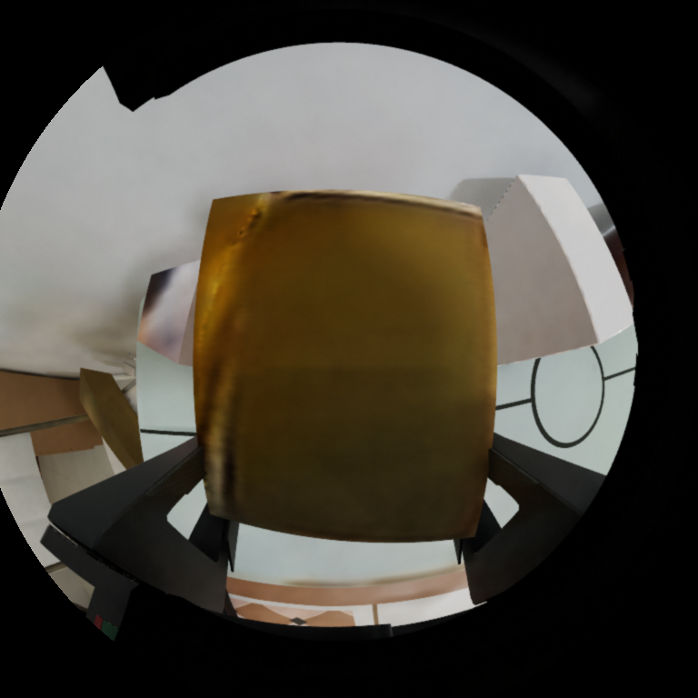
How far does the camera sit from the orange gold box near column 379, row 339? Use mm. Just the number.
69
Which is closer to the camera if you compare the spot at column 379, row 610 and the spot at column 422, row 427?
spot at column 422, row 427
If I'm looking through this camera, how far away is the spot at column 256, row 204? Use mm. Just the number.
82
